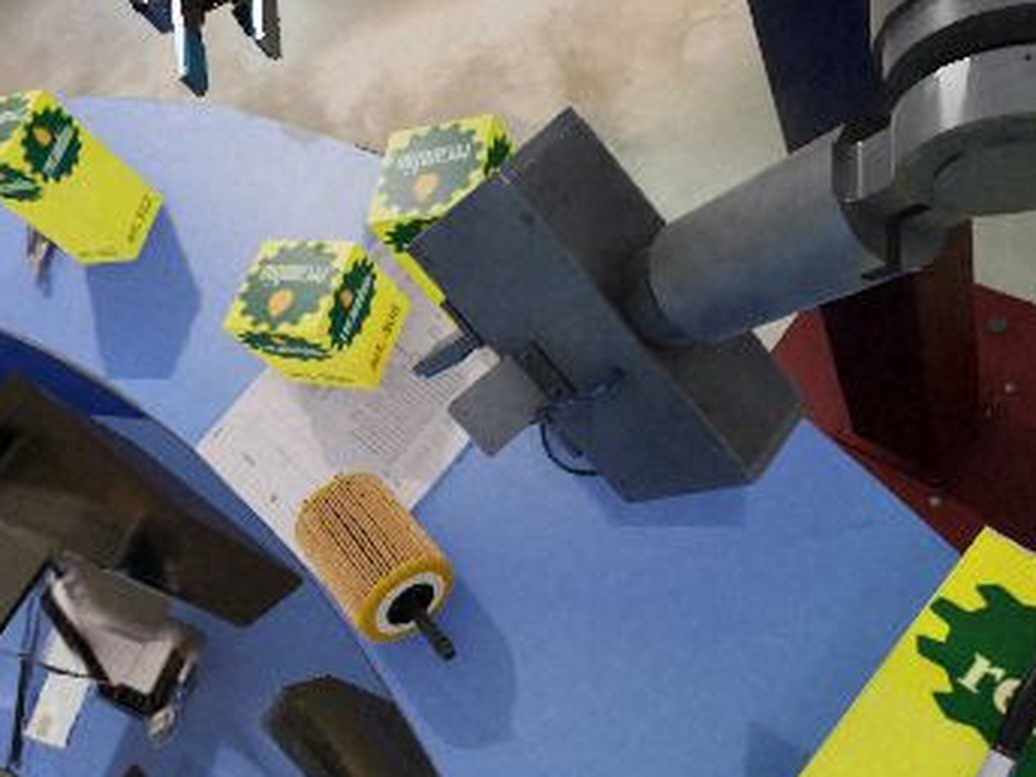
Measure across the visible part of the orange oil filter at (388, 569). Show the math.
Actual size: about 6.5 cm
Edges: (342, 607), (430, 537)
Size in the image = sqrt((430 - 342)^2 + (607 - 537)^2) = 112 px
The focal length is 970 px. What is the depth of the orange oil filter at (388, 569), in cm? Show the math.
Distance from the camera = focal length * actual size / size in the image = 970 * 6.5 / 112 = 56.3 cm
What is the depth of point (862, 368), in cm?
125.0
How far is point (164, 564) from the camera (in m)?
1.017
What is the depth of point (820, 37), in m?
0.790
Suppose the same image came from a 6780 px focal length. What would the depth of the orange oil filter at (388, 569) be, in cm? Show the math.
Distance from the camera = focal length * actual size / size in the image = 6780 * 6.5 / 112 = 393.5 cm
